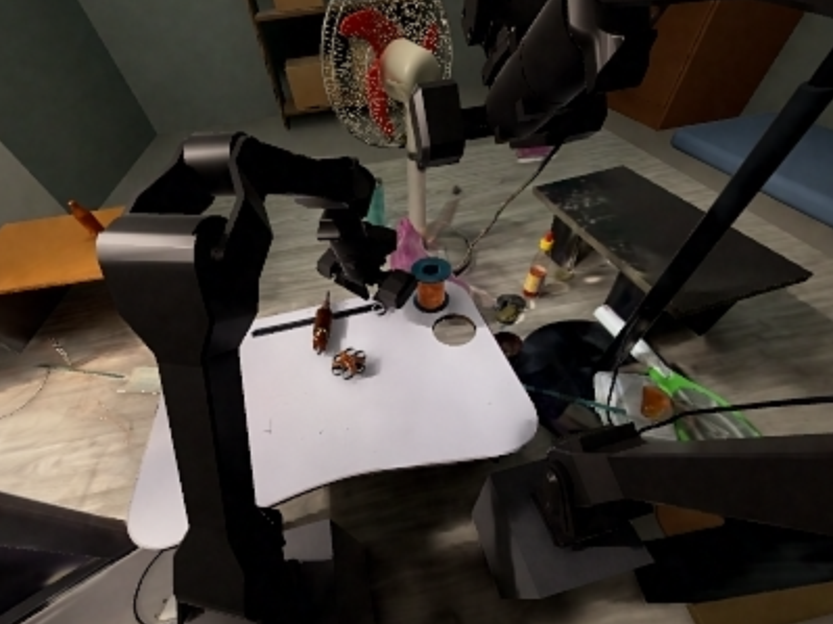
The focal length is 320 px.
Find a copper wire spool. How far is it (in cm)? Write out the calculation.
Pixel: (429, 291)
Endpoints: (431, 256), (431, 313)
Apparent span = 313 − 256 = 57 px
Real span ≈ 10.6 cm
Depth = focal length × real span / apparent span = 320 × 10.6 / 57 = 59.5 cm
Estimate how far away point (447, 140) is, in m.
0.283
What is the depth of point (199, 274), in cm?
17.6
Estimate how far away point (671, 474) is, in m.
0.201
